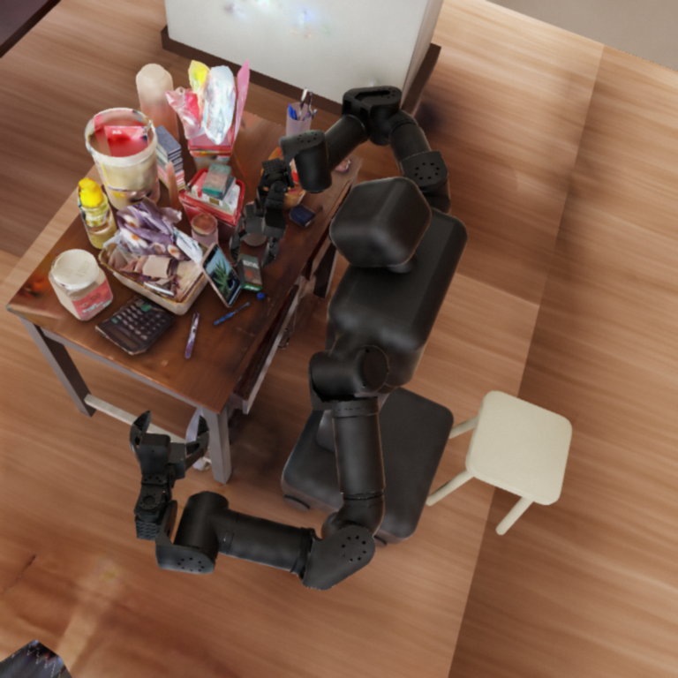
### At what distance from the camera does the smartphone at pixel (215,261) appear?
The camera is 1.52 m from the smartphone at pixel (215,261).

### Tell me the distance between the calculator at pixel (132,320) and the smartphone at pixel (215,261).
Somewhere around 0.25 m.

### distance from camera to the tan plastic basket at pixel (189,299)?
1.48 m from the camera.

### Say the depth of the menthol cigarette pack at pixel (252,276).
Roughly 1.62 m.

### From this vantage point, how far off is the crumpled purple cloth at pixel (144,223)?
I'd say 1.55 m.

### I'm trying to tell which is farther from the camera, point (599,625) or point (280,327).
It would be point (599,625).

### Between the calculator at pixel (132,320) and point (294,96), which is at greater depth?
Probably point (294,96).

